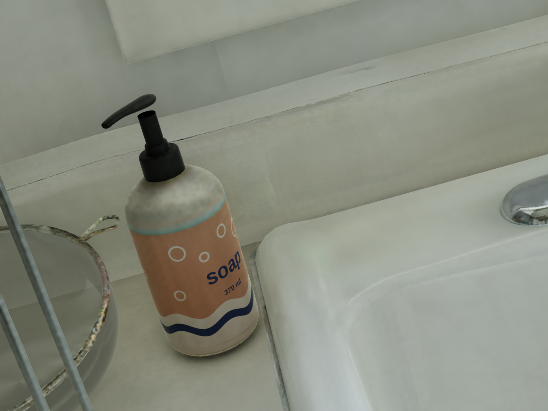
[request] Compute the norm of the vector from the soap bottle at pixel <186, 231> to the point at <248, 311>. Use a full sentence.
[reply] The vector from the soap bottle at pixel <186, 231> to the point at <248, 311> has a length of 8.1 centimetres.
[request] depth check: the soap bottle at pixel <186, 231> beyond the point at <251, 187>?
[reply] No
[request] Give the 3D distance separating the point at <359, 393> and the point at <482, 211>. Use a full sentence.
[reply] The real-world distance between the point at <359, 393> and the point at <482, 211> is approximately 21.5 centimetres.
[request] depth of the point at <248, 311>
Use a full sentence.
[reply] The distance from the camera to the point at <248, 311> is 67.8 centimetres.
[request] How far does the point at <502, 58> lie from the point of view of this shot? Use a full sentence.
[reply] The distance between the lens and the point at <502, 58> is 80.1 centimetres.
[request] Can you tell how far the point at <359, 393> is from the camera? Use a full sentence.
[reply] The range from the camera to the point at <359, 393> is 60.0 centimetres.
